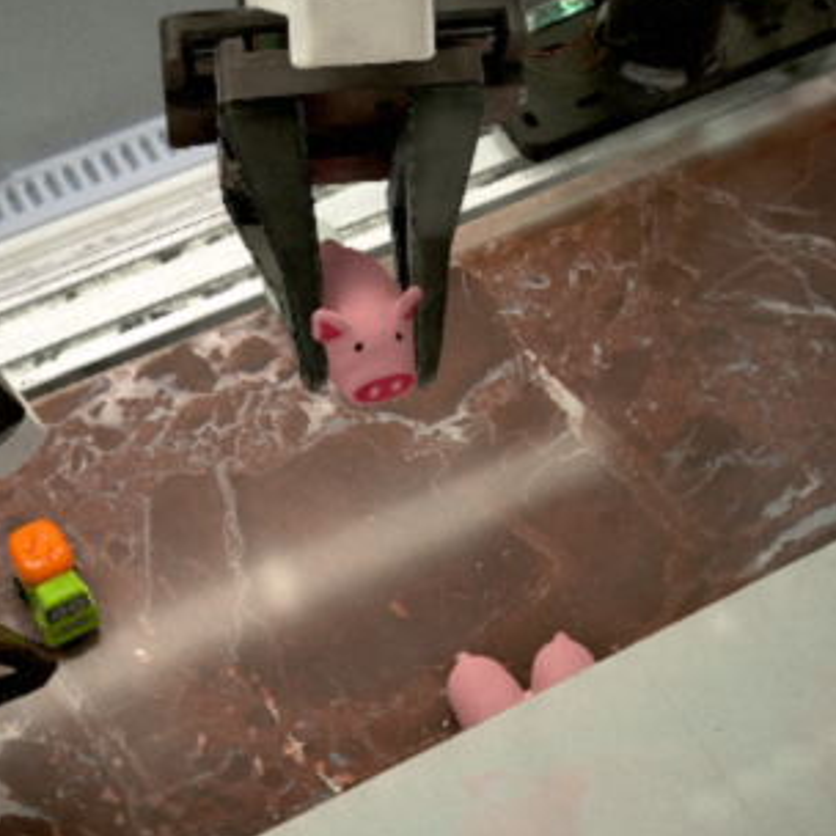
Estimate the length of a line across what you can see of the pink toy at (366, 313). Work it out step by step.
Physical size ≈ 4.3 cm
Endpoints: (363, 403), (368, 256)
Apparent size = sqrt((368 - 363)^2 + (403 - 256)^2) = 147 px
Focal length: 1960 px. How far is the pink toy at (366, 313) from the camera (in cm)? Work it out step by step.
Depth = focal length * physical size / apparent size = 1960 * 4.3 / 147 = 57.3 cm
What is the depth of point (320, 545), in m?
0.91
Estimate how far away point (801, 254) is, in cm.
99.1
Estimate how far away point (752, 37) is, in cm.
105.0
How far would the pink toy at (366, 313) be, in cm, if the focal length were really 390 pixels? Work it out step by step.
Depth = focal length * physical size / apparent size = 390 * 4.3 / 147 = 11.4 cm
